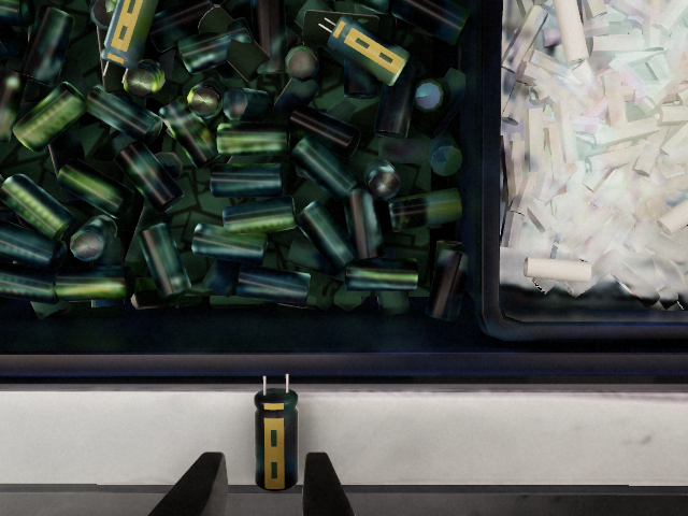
Question: Please estimate the real-world length of the tall green capacitor seen at (273, 473), taking its longest visible dimension. A rough figure will do. Use a full sentence.
Answer: End to end, the tall green capacitor seen at (273, 473) spans about 0.02 meters.

Question: Please estimate how far the tall green capacitor seen at (273, 473) lies from the off-white cylinder seen at (668, 219). A rough figure will do. Use a full sentence.
Answer: The actual distance between the tall green capacitor seen at (273, 473) and the off-white cylinder seen at (668, 219) is close to 0.11 meters.

